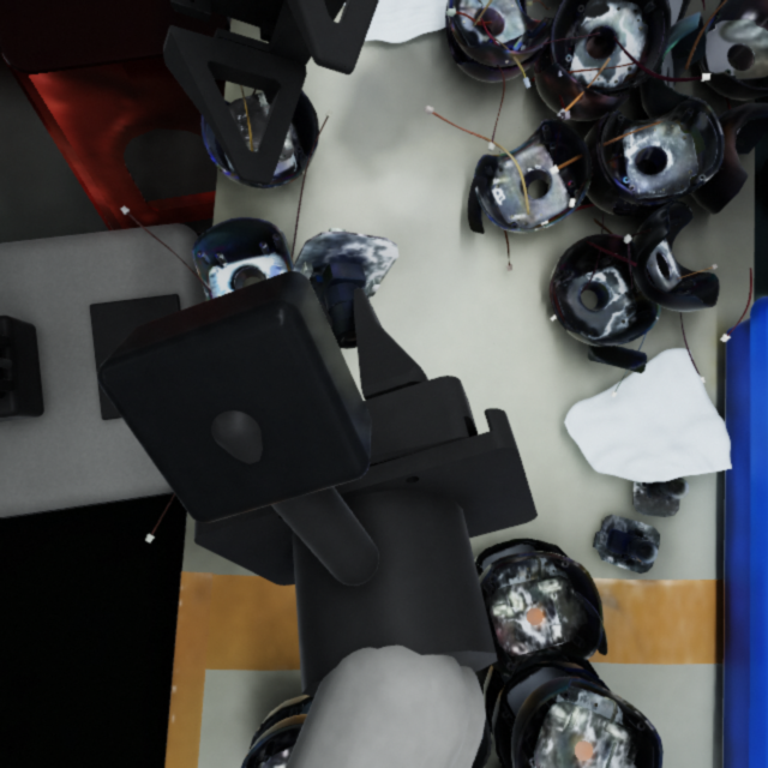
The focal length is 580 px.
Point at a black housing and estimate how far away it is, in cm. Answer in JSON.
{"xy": [504, 23], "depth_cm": 45.5}
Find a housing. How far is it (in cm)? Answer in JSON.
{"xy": [661, 281], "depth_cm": 44.7}
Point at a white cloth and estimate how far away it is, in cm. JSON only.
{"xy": [623, 441], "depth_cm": 45.2}
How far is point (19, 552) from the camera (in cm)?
114.6
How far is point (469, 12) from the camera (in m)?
0.445
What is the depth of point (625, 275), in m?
0.464
